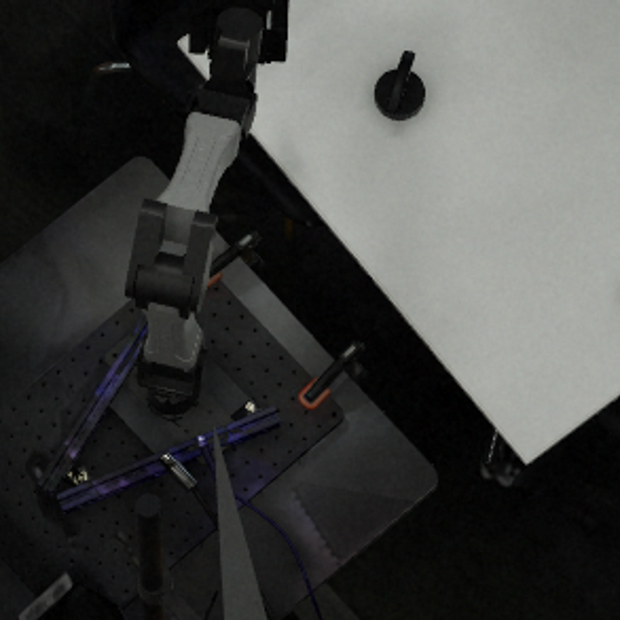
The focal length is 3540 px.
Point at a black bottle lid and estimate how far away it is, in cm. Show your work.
Position in the image: (400, 100)
Endpoints: (374, 95), (421, 80)
Size in pixels = √((421 - 374)² + (95 - 80)²) = 49 px
Physical size ≈ 6.7 cm
Depth = focal length · physical size / size in pixels = 3540 · 6.7 / 49 = 484.0 cm
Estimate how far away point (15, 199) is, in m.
5.546
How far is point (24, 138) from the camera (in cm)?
557.6
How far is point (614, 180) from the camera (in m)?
4.743
